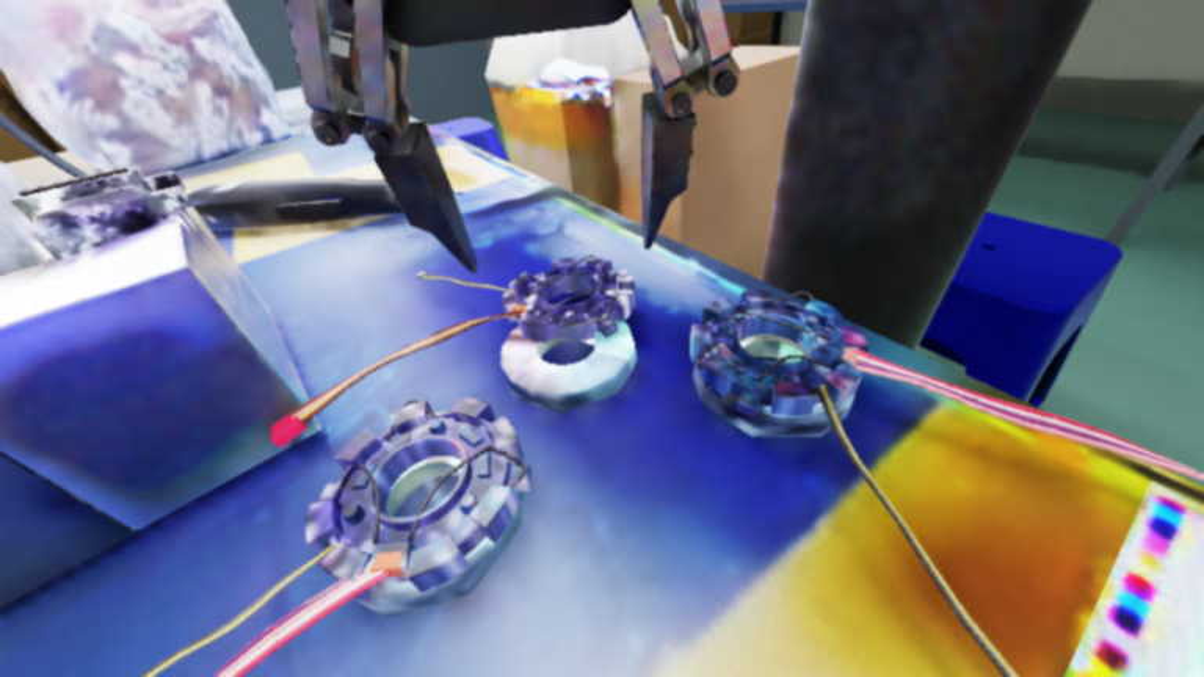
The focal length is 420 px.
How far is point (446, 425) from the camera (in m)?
0.151
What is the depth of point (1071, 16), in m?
0.192
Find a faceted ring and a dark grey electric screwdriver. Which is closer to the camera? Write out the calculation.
Faceted ring: pixel (764, 414), depth ≈ 14.9 cm
Dark grey electric screwdriver: pixel (282, 195), depth ≈ 33.2 cm
Depths: 14.9 < 33.2
Closer: faceted ring
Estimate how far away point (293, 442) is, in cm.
16.7
